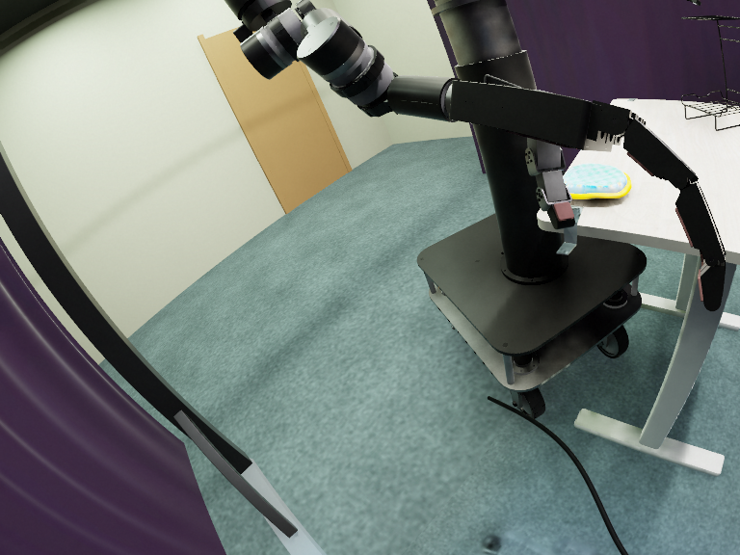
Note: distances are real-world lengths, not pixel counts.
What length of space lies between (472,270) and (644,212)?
63.6 cm

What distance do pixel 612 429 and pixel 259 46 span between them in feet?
4.093

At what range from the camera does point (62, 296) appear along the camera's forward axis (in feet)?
2.217

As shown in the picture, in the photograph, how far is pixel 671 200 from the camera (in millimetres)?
375

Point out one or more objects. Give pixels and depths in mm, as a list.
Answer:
- oval teal sponge (607, 178): 429 mm

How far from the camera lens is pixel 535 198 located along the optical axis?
73.1 cm

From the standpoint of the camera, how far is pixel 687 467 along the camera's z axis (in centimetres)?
56.6

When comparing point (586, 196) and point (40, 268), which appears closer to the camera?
point (586, 196)

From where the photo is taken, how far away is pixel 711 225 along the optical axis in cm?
15.0

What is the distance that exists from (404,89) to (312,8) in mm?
319

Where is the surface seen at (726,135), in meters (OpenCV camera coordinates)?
(0.780, -0.312, 0.437)

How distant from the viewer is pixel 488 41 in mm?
558

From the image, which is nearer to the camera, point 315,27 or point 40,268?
point 315,27

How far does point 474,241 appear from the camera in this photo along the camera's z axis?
3.703 feet

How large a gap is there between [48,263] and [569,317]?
1.306m

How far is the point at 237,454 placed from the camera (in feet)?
3.656

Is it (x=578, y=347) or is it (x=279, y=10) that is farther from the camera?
(x=578, y=347)

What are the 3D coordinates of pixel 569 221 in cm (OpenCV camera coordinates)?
(22.4, -6.3, 34.6)
